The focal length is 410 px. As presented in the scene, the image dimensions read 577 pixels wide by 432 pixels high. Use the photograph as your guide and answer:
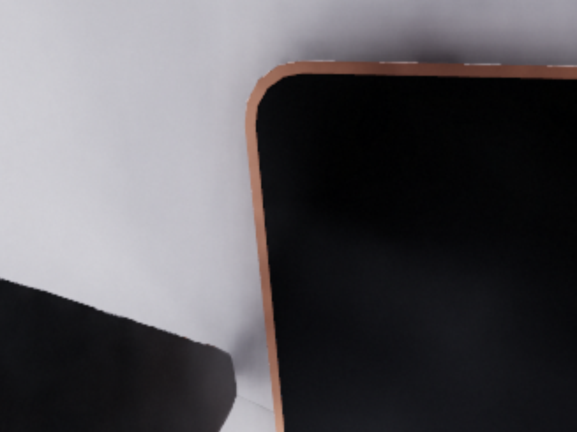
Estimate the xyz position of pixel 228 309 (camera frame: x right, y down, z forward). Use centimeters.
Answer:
(-1.1, 2.0, 9.4)

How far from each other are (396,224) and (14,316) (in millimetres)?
49

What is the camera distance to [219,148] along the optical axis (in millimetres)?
84

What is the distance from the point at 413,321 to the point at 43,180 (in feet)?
0.250

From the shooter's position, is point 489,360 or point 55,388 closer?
point 55,388

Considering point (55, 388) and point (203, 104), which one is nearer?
point (55, 388)

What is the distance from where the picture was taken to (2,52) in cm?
8.9

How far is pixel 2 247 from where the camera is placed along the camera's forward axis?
10.3cm

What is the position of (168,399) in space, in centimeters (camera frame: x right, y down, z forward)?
(-1.6, 2.8, 6.8)

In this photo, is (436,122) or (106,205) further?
(106,205)

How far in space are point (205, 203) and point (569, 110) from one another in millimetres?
68

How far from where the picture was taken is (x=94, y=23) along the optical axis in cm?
8.3

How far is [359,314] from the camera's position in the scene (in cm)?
7.6

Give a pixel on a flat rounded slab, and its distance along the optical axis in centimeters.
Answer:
[456,256], 6.8 centimeters

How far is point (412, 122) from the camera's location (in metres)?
0.063

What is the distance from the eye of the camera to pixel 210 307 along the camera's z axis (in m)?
0.095

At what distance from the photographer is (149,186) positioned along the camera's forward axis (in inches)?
3.53

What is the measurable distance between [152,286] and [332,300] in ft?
0.133
